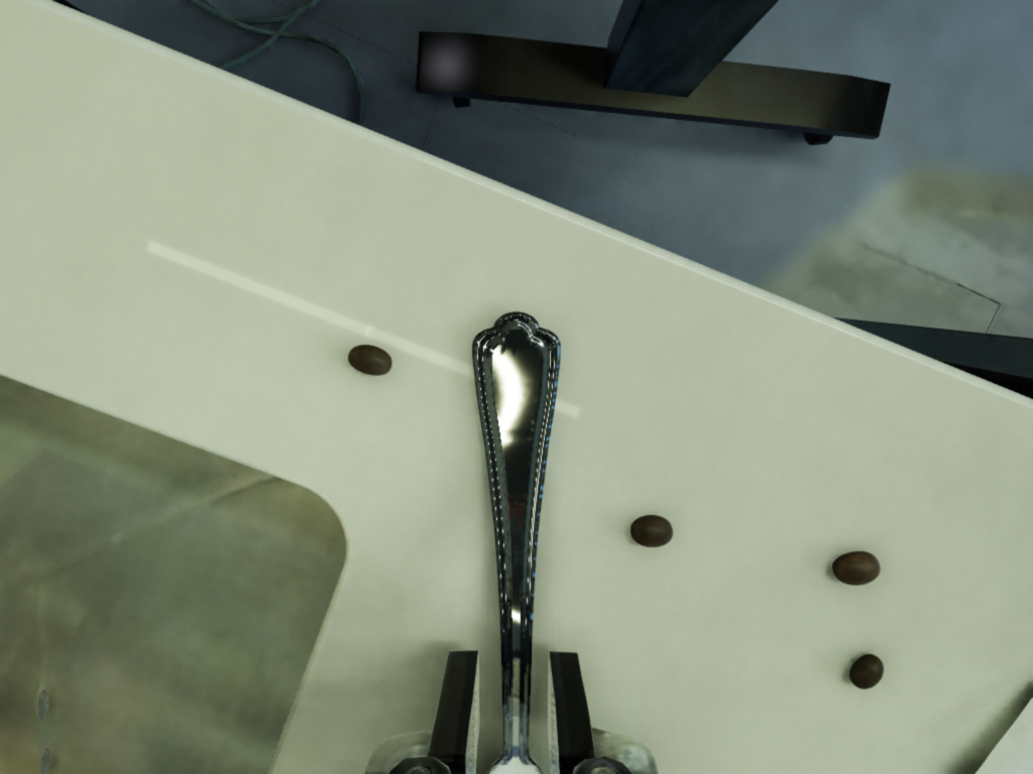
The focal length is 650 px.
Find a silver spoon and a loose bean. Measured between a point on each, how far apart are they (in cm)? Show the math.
Silver spoon: pixel (508, 387), depth: about 15.2 cm
Loose bean: pixel (359, 358), depth: about 14.9 cm
Gap in the image plane: about 3.5 cm
Depth gap = 15.2 - 14.9 = 0.3 cm
Straight-line distance = sqrt(gap in the image plane^2 + depth gap^2) = sqrt(3.5^2 + 0.3^2) = 3.5 cm
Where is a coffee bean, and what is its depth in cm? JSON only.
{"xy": [855, 565], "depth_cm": 15.7}
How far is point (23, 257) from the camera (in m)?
0.15
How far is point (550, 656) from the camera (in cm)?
15.2
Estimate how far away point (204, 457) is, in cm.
32.8
